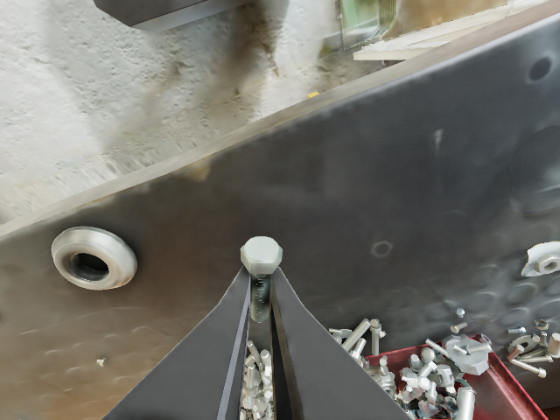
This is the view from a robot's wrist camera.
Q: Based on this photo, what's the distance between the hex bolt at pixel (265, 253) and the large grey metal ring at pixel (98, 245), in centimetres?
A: Around 11.4 centimetres.
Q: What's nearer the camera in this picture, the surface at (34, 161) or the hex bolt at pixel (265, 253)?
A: The hex bolt at pixel (265, 253).
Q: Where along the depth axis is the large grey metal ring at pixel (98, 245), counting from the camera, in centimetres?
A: Around 14.4 centimetres.
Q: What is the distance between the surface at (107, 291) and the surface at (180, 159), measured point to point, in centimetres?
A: Around 11.2 centimetres.
